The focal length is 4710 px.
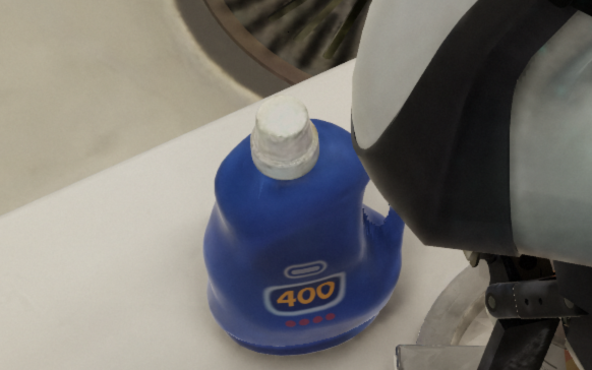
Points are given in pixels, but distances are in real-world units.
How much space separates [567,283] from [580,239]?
181mm

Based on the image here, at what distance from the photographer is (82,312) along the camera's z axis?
178.6cm

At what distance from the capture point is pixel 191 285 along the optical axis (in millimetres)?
1790

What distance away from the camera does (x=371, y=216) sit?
5.756 feet

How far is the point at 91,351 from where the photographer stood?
177.6 cm

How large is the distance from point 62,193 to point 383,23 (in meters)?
0.529

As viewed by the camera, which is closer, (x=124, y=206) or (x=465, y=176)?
(x=465, y=176)

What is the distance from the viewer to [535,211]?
1.292 m

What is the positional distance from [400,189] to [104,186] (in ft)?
1.733

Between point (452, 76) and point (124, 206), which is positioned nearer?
point (452, 76)

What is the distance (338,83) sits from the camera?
1.838 meters

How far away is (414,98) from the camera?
1.279 metres

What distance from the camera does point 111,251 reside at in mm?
1800

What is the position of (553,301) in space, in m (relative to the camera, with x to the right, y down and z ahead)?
(0.084, 0.038, 1.529)

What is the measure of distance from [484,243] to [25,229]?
1.724ft

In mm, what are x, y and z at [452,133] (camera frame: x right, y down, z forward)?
(42, -14, 1272)
